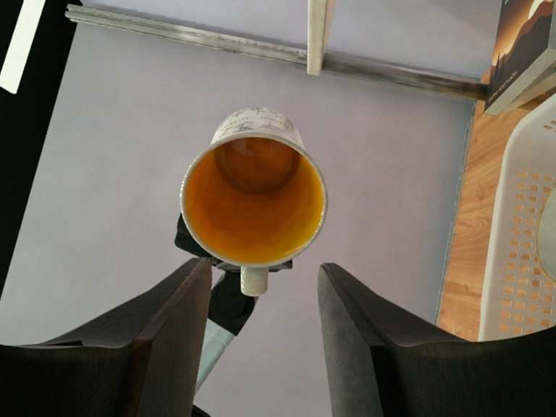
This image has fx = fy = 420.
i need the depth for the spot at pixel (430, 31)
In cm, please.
80.7 cm
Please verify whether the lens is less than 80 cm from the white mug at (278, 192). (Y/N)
Y
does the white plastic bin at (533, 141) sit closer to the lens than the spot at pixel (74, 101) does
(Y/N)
Y
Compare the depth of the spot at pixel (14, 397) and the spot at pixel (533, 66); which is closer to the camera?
The spot at pixel (14, 397)
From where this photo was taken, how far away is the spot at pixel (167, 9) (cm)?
94.3 cm
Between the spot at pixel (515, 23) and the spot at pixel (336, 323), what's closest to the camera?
The spot at pixel (336, 323)
